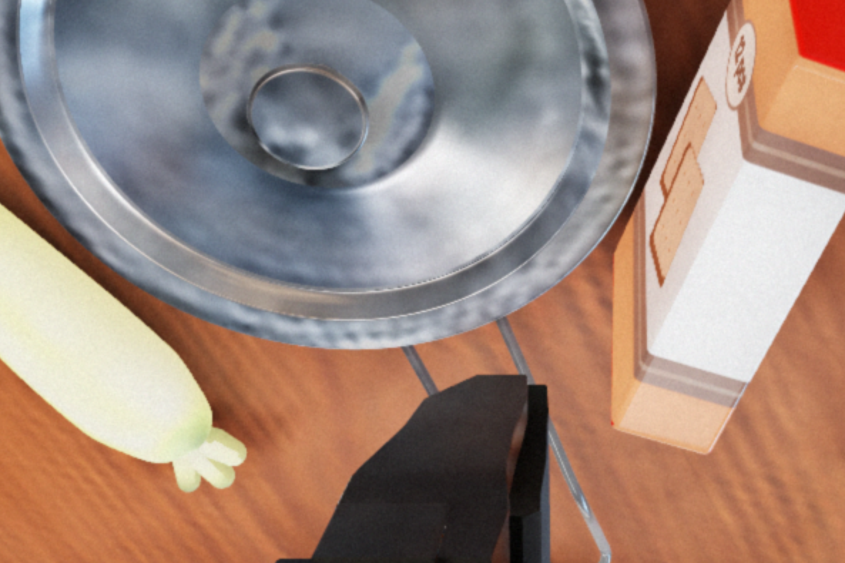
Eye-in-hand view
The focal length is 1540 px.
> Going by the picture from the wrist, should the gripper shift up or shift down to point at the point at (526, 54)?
up
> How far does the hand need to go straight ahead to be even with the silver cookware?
approx. 6.1 centimeters
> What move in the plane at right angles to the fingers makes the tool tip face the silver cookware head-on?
5.7 centimeters left / 4.6 centimeters up
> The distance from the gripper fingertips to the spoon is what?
approx. 14.6 centimeters
